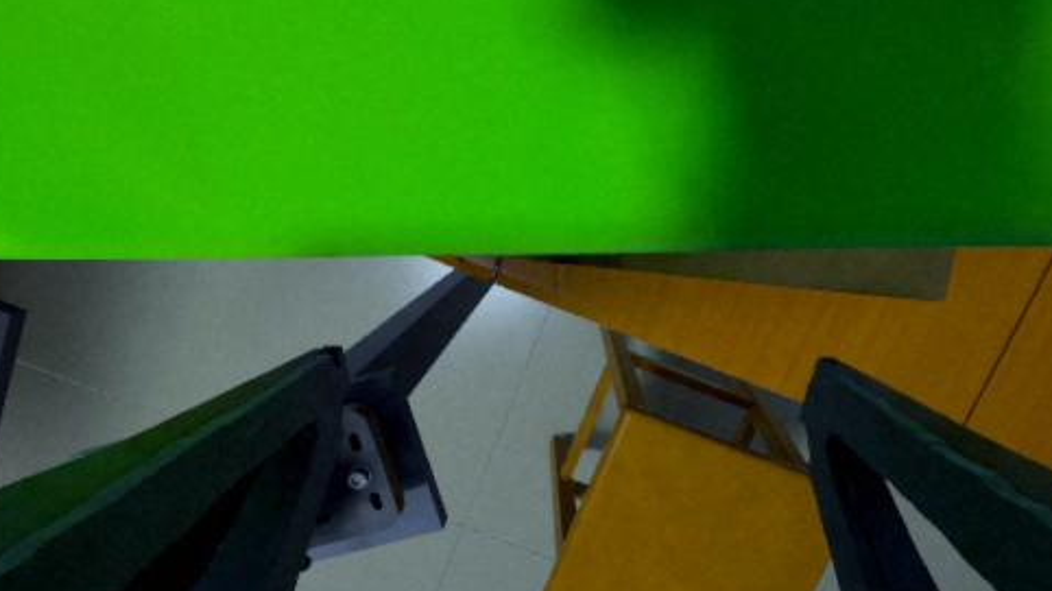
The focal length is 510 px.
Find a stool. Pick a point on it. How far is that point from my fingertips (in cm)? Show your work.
Where the fingertips would meet: pixel (570, 381), depth ≈ 9.9 cm
Stool: pixel (634, 568), depth ≈ 65.3 cm
Forward = object depth - fingertip depth = 65.3 - 9.9 = 55.4 cm
Right of the fingertips ≈ 9.1 cm
Down from the fingertips ≈ 38.3 cm
Straight-line distance = sqrt(forward^2 + right^2 + down^2) = sqrt(55.4^2 + 9.1^2 + 38.3^2) = 68.0 cm
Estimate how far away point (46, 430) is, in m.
1.136
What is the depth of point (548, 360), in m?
1.086
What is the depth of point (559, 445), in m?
1.060
